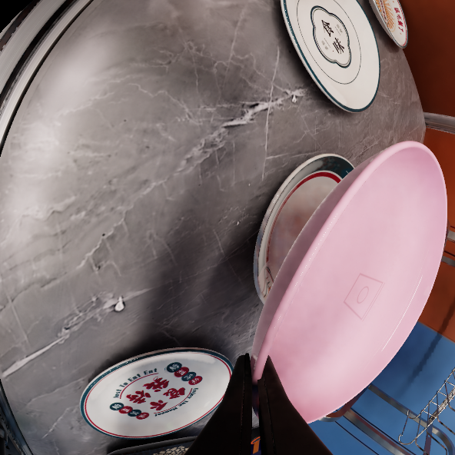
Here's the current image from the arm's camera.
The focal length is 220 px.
Seen from the camera, the white plate seen at (347, 54) lies at a depth of 19 centimetres.
Relative to the end effector, the white plate seen at (347, 54) falls on the right.
Expressed in the hand's own frame, the displacement to the silver dish rack seen at (350, 413) is 16 centimetres to the right, 26 centimetres down and 7 centimetres forward.
The up/down offset of the white plate seen at (347, 54) from the tool axis, in the tool frame, is 24 centimetres up.
